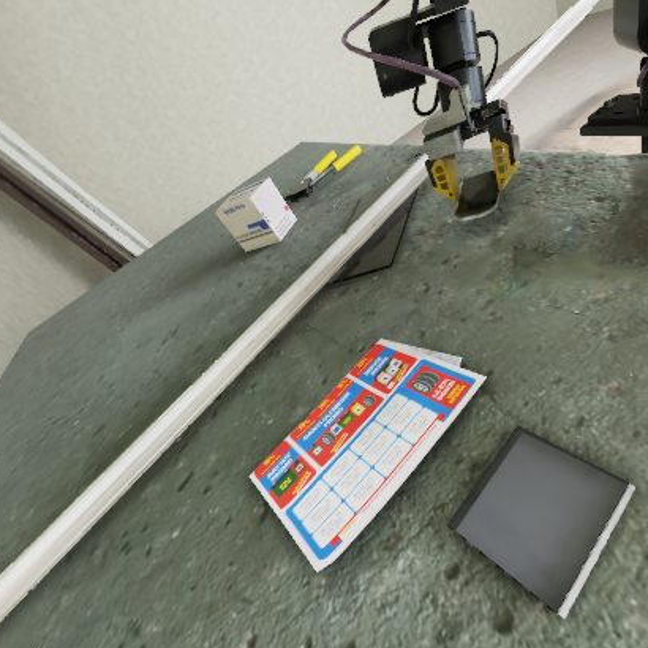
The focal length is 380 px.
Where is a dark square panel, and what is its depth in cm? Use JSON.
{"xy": [547, 495], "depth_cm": 25.4}
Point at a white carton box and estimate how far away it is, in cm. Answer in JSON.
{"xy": [248, 210], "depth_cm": 80.3}
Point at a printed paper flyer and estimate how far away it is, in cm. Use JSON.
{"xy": [331, 452], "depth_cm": 36.3}
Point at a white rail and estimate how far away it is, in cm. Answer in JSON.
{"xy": [29, 574], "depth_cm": 42.4}
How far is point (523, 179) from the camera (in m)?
0.56
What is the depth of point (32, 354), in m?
1.14
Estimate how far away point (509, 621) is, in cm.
22.5
